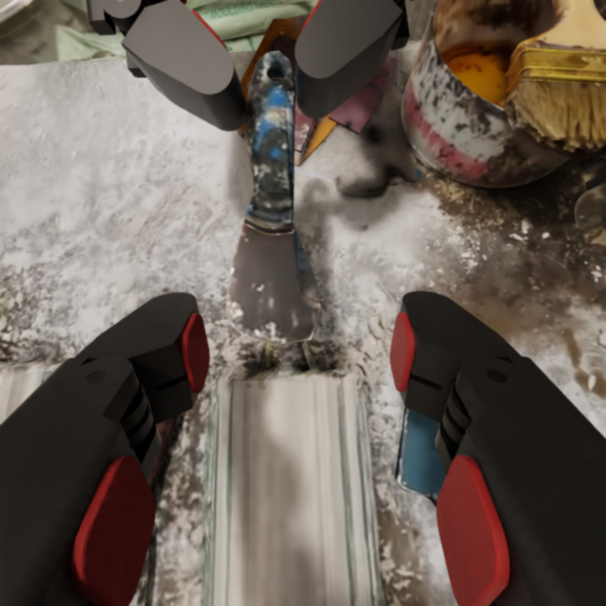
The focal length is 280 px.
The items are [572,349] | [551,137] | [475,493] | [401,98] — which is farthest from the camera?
[401,98]

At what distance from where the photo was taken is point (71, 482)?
0.065m

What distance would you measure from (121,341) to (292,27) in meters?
0.412

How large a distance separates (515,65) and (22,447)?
335mm

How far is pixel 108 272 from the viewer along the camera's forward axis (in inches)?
10.56

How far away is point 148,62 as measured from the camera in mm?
143

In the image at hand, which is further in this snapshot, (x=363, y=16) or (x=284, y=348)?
(x=284, y=348)

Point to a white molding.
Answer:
[305, 451]

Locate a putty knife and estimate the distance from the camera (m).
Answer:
(280, 296), 0.155 m

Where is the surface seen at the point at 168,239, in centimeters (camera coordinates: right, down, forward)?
(-13.1, -6.2, 27.5)

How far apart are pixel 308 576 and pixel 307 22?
0.321 metres

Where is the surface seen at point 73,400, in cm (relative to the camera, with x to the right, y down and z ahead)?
(-7.0, 3.0, 8.6)

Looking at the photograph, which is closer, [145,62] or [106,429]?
[106,429]

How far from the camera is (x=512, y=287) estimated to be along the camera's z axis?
25.3cm

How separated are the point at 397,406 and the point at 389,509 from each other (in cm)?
7.4

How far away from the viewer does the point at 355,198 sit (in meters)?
0.280

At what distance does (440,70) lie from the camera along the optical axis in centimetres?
22.5

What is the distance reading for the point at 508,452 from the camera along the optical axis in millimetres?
71

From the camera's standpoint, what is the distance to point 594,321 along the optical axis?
244 mm
